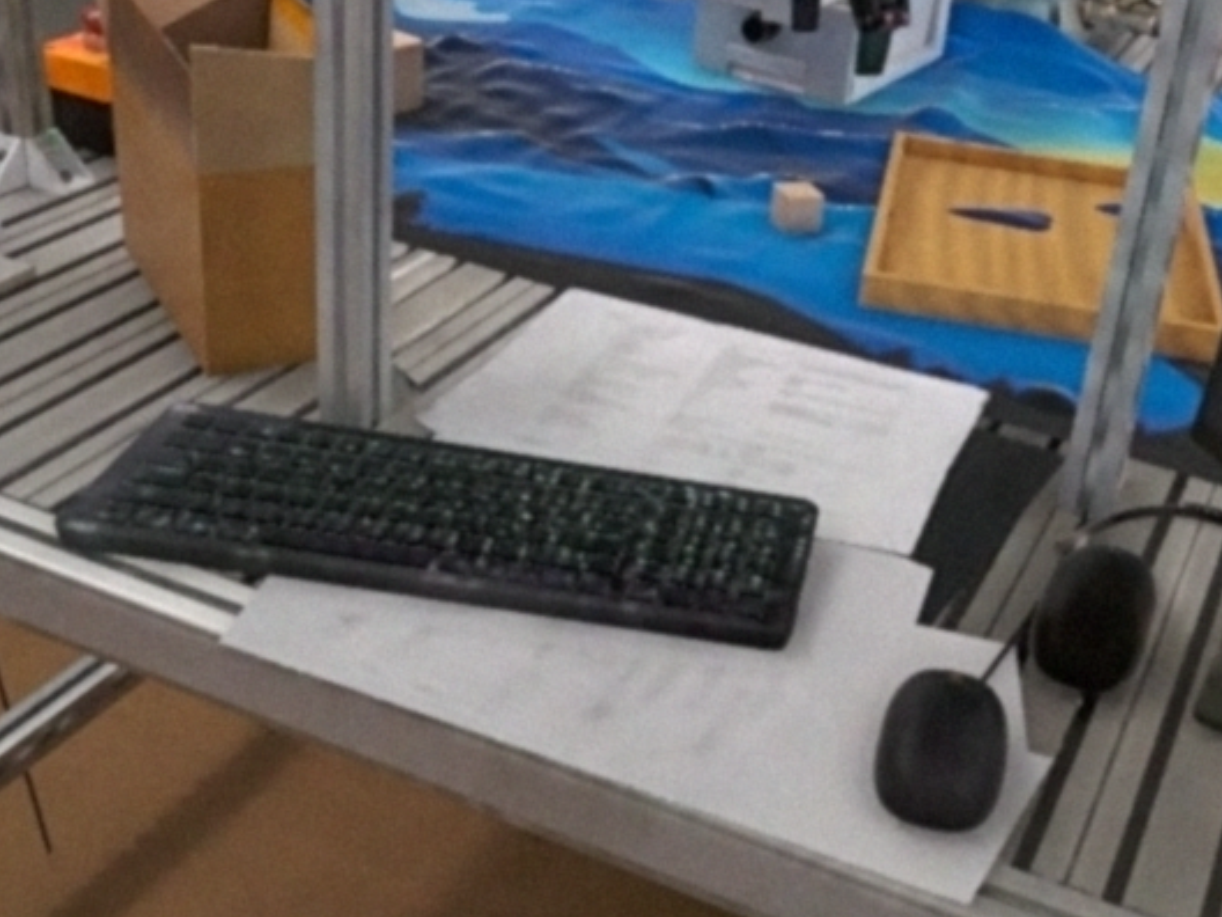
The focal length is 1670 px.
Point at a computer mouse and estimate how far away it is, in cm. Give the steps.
Location: (952, 716)
Opposite edges: (879, 734), (1006, 766)
Span in pixels = sqrt((1006 - 879)^2 + (766 - 734)^2) = 131 px
Real span: about 5.7 cm
Distance = focal length * real span / span in pixels = 1670 * 5.7 / 131 = 72.7 cm
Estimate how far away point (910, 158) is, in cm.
145.2
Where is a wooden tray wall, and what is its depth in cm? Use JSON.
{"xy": [906, 288], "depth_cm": 118.0}
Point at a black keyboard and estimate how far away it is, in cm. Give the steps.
Location: (565, 570)
Opposite edges: (102, 470), (804, 574)
Span in pixels = sqrt((804 - 102)^2 + (574 - 470)^2) = 710 px
Real span: about 37.0 cm
Distance = focal length * real span / span in pixels = 1670 * 37.0 / 710 = 87.0 cm
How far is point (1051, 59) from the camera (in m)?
1.730
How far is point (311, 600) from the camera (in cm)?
81.5
